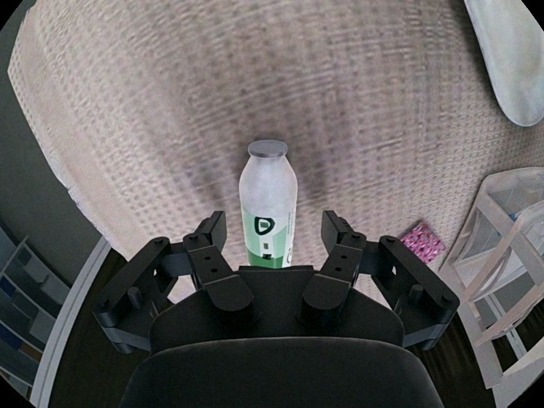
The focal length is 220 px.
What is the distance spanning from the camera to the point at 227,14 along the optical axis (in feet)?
0.301

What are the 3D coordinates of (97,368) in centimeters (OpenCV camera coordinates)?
(-43.8, 41.3, 32.1)

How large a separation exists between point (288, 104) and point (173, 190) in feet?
0.353

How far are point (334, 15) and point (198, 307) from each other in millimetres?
157

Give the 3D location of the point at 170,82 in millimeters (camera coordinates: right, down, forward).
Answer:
(-63, -76, 114)

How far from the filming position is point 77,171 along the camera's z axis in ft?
0.479

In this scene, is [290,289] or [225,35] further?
[225,35]

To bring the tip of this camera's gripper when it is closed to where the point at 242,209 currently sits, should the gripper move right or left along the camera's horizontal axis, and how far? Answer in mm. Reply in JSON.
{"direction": "left", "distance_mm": 20}

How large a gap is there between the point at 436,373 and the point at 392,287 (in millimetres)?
891

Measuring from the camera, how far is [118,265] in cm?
56.9

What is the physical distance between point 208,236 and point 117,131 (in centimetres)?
10.7

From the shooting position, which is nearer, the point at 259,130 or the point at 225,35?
the point at 225,35

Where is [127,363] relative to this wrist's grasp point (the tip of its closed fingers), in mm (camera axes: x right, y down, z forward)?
(-371, 392, 222)

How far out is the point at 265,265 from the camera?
158 mm

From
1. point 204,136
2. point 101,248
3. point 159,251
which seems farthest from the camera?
point 101,248

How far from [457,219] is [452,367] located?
77.8 centimetres

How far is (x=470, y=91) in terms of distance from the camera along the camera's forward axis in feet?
0.357

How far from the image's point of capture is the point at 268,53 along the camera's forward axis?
0.354ft

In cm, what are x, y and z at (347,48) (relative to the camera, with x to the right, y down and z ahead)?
(4.5, -9.3, 10.4)

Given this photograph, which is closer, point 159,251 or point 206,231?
point 159,251

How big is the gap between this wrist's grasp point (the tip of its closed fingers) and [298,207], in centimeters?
3.1

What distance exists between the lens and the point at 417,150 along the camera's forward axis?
0.144 meters

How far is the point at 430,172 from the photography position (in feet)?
0.513

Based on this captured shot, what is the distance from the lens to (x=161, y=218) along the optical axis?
18.0 cm

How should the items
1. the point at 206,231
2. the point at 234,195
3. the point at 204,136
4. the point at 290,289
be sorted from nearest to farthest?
the point at 290,289, the point at 206,231, the point at 204,136, the point at 234,195

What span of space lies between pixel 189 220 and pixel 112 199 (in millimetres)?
77

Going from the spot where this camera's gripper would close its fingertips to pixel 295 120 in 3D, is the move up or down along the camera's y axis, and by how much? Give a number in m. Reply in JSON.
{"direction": "up", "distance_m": 0.067}
